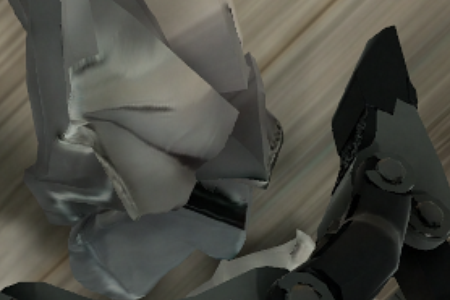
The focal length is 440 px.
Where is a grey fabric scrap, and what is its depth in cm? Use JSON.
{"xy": [114, 159], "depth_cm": 10.7}
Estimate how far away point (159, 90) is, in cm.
9.2
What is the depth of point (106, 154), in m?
0.11
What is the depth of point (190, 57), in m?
0.12
